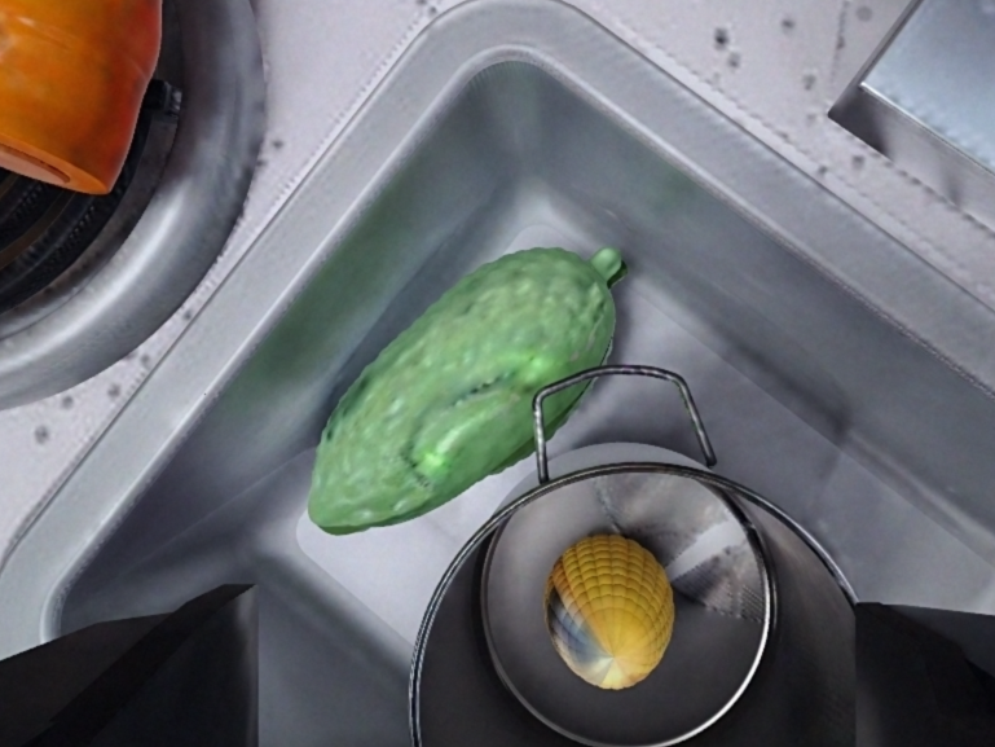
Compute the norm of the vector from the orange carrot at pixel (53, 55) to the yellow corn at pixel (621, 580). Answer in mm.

That's roughly 162 millimeters.

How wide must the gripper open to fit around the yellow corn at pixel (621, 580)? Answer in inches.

That'd be about 1.3 inches.

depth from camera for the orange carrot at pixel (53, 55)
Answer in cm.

That's 11.0 centimeters.

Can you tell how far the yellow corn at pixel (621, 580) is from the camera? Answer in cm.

17.4 centimeters.

